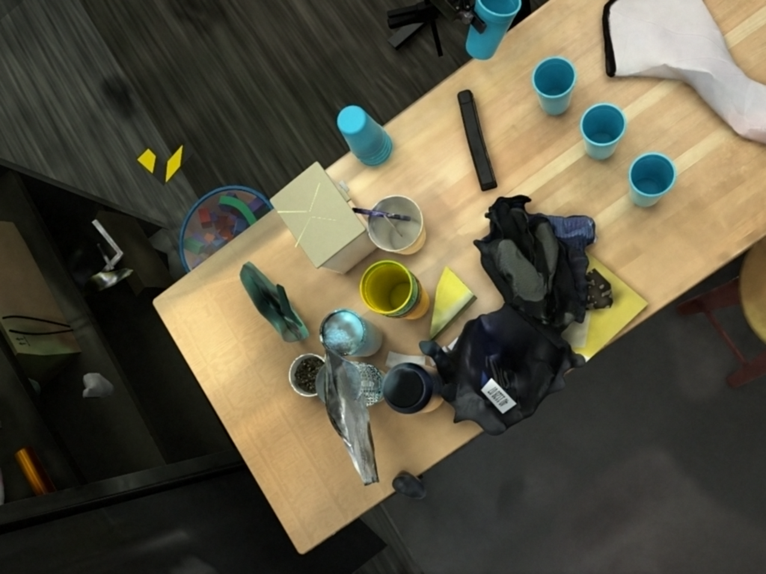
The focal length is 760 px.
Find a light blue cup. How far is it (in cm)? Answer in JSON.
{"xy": [602, 139], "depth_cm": 140.5}
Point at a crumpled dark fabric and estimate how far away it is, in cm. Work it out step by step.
Pixel: (480, 382)
Endpoints: (441, 396), (554, 345)
Apparent size = sqrt((554 - 441)^2 + (396 - 345)^2) = 124 px
Physical size ≈ 21.9 cm
Depth = focal length * physical size / apparent size = 760 * 21.9 / 124 = 134.2 cm
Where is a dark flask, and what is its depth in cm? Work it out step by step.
Pixel: (415, 391)
Endpoints: (414, 363), (414, 413)
Apparent size = 413 - 363 = 50 px
Physical size ≈ 8.4 cm
Depth = focal length * physical size / apparent size = 760 * 8.4 / 50 = 127.7 cm
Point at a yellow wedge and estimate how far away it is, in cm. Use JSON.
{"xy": [454, 290], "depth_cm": 138.8}
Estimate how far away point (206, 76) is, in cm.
281.3
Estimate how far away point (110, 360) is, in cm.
185.7
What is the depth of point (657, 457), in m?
2.257
